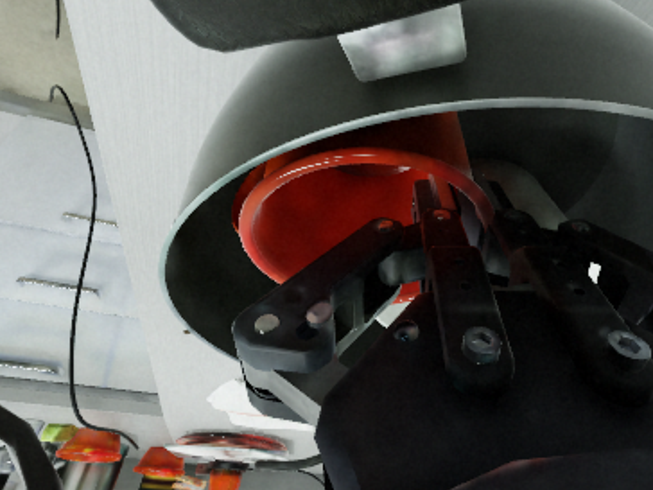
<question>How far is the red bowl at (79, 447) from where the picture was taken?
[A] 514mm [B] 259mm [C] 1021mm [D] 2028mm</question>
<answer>C</answer>
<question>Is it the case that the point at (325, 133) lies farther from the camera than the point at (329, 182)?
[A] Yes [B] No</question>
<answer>B</answer>
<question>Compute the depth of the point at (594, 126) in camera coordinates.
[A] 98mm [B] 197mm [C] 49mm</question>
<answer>B</answer>
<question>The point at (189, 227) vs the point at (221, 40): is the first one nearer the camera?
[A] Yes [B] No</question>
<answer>B</answer>
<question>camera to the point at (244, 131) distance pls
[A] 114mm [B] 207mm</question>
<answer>A</answer>
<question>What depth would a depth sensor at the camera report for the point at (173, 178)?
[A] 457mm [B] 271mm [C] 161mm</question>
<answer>B</answer>
